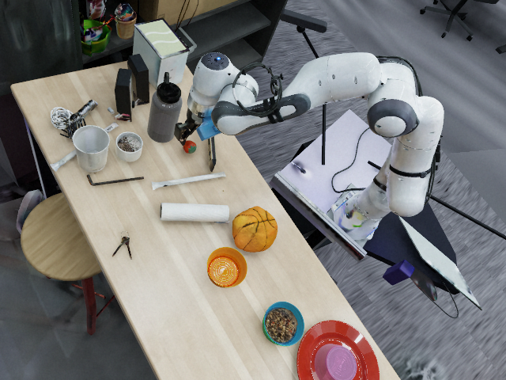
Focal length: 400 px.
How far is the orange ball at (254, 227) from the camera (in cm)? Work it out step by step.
True size ≈ 14.1 cm
Edge pixels: (254, 205), (254, 252)
Size in pixels = 252 - 205 = 47 px
Distance from the camera = focal length × true size / size in pixels = 400 × 14.1 / 47 = 120.0 cm
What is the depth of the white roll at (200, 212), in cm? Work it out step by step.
True size ≈ 20.7 cm
Edge pixels: (159, 211), (229, 214)
Size in pixels = √((229 - 159)² + (214 - 211)²) = 70 px
Distance from the camera = focal length × true size / size in pixels = 400 × 20.7 / 70 = 118.3 cm
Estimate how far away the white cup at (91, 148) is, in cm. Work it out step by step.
True size ≈ 14.2 cm
Edge pixels: (91, 125), (91, 172)
Size in pixels = 172 - 125 = 47 px
Distance from the camera = focal length × true size / size in pixels = 400 × 14.2 / 47 = 120.9 cm
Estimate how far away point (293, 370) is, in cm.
110.2
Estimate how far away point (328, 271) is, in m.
2.397
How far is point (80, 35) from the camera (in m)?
1.591
